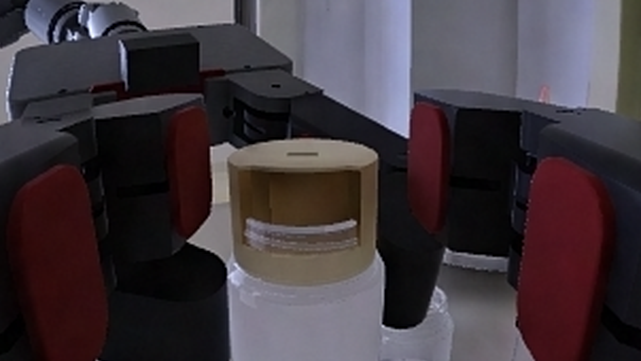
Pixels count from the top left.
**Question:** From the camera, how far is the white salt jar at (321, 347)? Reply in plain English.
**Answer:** It's 0.152 meters away.

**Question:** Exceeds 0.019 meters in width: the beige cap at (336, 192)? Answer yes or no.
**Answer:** Yes

